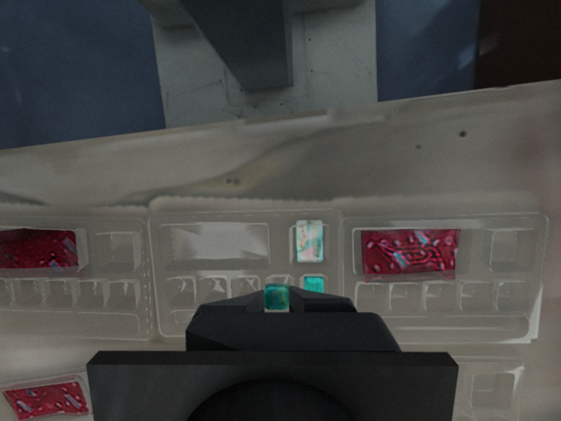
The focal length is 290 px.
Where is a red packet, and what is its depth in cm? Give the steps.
Position in the image: (437, 245)
Endpoints: (361, 251), (457, 251)
Apparent size = 457 - 361 = 96 px
Physical size ≈ 7.3 cm
Distance = focal length × physical size / apparent size = 290 × 7.3 / 96 = 22.1 cm
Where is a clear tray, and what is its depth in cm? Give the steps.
Position in the image: (112, 256)
Endpoints: (76, 338), (78, 216)
Apparent size = √((78 - 76)² + (338 - 216)²) = 122 px
Physical size ≈ 10.3 cm
Distance = focal length × physical size / apparent size = 290 × 10.3 / 122 = 24.5 cm
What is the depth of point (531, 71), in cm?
66.8
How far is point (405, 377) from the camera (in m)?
0.080
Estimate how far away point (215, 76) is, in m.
0.672
